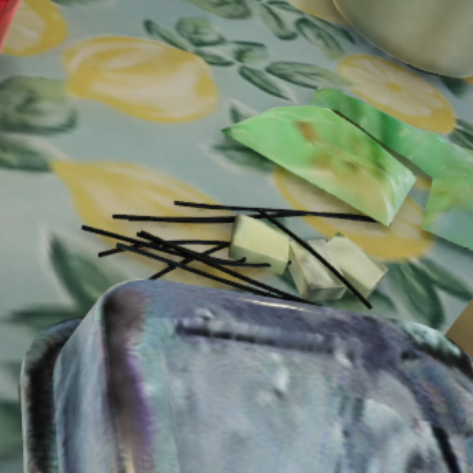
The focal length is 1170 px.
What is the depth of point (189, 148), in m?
0.522
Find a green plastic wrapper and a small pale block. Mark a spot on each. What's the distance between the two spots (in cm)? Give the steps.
Green plastic wrapper: pixel (305, 151), depth ≈ 54.4 cm
Small pale block: pixel (315, 283), depth ≈ 47.4 cm
Offset across the image ≈ 6.4 cm
Depth offset = 54.4 − 47.4 = 7.0 cm
Total distance = √(offset across the image² + depth offset²) = √(6.4² + 7.0²) = 9.5 cm
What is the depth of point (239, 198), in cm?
51.0
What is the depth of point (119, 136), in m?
0.505
